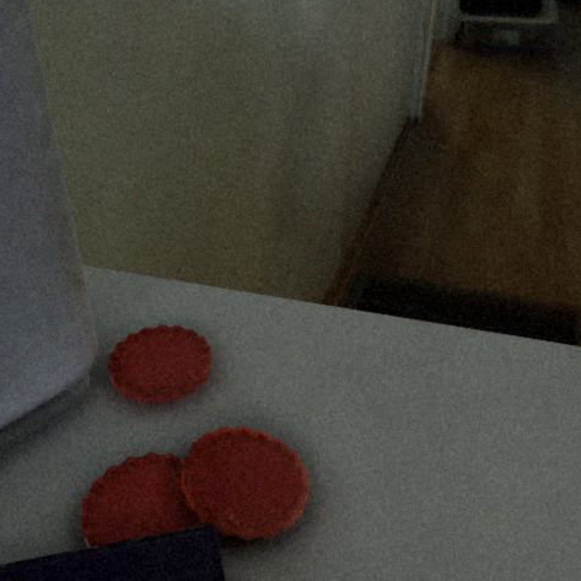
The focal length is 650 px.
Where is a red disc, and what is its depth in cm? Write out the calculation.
Position in the image: (232, 495)
Opposite edges: (183, 469), (308, 496)
Size in pixels = √((308 - 183)² + (496 - 469)²) = 128 px
Physical size ≈ 3.2 cm
Depth = focal length × physical size / size in pixels = 650 × 3.2 / 128 = 16.2 cm
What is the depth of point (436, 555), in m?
0.155
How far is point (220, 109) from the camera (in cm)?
61.8
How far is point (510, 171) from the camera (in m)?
1.783
